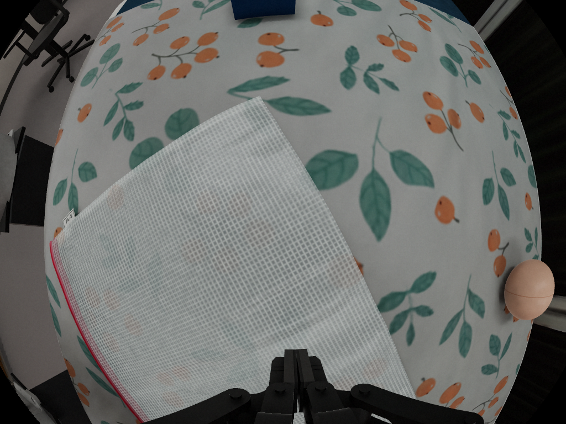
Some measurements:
[request] The peach ball at [519, 287] is how far from the spot at pixel [390, 36] in m? Roughly is fine. Digits only.
[reply] 0.28
[request] The spot at pixel [210, 55] is how far from the spot at pixel [398, 94] in m? Roughly is fine. Digits only.
[reply] 0.17
[request] The spot at pixel [55, 198] is how far from the spot at pixel [456, 139] in m? Roughly is fine. Digits only.
[reply] 0.41
[request] The spot at pixel [307, 159] is how far from the spot at pixel [412, 353] in m? Roughly is fine. Digits only.
[reply] 0.18
[request] From this vantage point, how far off is the spot at pixel [398, 94] in m? Roughly is fine. Digits only.
[reply] 0.16
